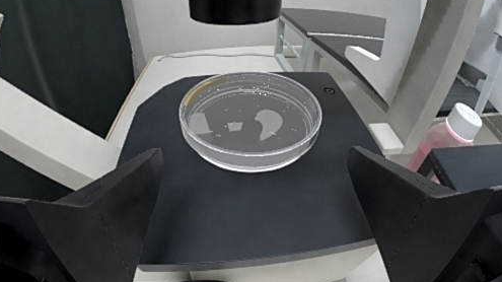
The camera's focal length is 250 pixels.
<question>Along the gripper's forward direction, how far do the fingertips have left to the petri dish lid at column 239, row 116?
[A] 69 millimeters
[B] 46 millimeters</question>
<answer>[B]</answer>
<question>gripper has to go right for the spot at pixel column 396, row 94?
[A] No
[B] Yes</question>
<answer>[B]</answer>
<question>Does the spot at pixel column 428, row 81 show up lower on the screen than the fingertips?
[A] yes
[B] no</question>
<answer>[B]</answer>
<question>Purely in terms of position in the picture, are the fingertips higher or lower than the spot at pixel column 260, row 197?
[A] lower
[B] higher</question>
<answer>[B]</answer>
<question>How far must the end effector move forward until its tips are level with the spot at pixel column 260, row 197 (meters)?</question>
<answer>0.008 meters</answer>
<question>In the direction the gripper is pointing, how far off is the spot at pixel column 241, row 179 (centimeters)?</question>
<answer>2.0 centimeters</answer>
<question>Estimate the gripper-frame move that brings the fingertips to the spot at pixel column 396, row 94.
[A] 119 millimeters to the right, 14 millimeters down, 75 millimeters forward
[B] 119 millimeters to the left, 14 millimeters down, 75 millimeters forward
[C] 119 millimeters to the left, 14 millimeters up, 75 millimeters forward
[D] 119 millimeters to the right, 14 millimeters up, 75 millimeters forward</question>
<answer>[D]</answer>
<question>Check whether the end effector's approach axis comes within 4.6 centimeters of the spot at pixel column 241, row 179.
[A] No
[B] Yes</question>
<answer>[B]</answer>
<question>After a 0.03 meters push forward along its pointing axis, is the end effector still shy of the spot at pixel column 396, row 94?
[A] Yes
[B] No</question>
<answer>[A]</answer>
